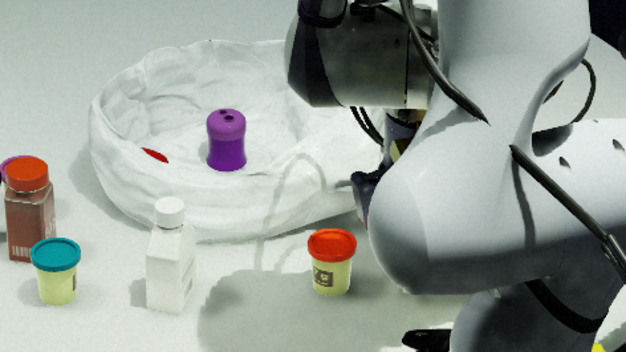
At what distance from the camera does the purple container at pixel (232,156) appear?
2.37 meters
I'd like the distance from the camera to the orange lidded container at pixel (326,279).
2.18 meters
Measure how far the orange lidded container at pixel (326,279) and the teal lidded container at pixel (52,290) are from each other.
0.28 meters
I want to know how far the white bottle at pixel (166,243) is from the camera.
2.13 meters
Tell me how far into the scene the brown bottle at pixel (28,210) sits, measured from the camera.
2.19 meters
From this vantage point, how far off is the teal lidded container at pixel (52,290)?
2.16 meters
